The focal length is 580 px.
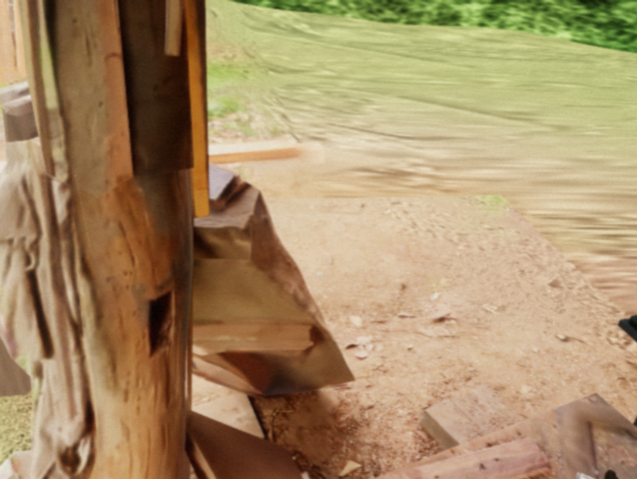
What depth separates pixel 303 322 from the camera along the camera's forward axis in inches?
52.45

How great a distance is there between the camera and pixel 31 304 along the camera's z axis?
0.851 meters

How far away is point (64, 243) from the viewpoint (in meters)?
0.793

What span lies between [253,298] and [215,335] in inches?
9.25

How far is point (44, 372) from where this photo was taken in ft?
3.009

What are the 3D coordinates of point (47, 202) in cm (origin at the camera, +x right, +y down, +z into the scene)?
(-35.6, -4.8, 76.4)

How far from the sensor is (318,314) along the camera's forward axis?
1316 mm

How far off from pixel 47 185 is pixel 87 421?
0.437m

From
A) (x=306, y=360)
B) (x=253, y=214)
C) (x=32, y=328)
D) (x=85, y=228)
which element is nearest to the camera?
(x=85, y=228)

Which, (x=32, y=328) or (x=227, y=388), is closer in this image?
(x=32, y=328)

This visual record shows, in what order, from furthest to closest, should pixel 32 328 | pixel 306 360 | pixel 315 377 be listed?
pixel 315 377, pixel 306 360, pixel 32 328

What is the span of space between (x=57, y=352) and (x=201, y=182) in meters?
0.357

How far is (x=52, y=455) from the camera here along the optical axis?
101.8 centimetres

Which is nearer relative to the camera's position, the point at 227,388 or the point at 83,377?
the point at 83,377

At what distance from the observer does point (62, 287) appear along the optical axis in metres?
0.835

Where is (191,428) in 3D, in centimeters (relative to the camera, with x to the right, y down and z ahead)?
(-27.1, 40.1, 123.7)

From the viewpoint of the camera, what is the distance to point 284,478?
142.9 centimetres

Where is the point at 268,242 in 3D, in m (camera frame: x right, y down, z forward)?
(-0.097, 0.006, 1.120)

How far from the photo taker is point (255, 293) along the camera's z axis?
1.218 metres

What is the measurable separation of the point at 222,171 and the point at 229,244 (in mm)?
146

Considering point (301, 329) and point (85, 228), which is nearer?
point (85, 228)

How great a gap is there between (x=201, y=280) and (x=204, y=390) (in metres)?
0.694

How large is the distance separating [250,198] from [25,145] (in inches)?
16.23
